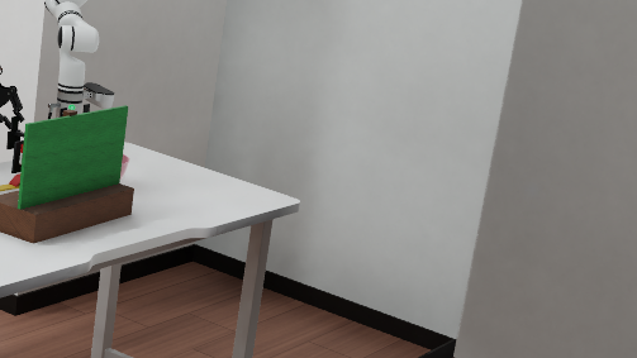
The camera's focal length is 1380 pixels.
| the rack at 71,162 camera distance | 306cm. |
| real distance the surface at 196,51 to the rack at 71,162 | 189cm. |
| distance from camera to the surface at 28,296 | 449cm. |
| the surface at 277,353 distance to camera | 447cm. |
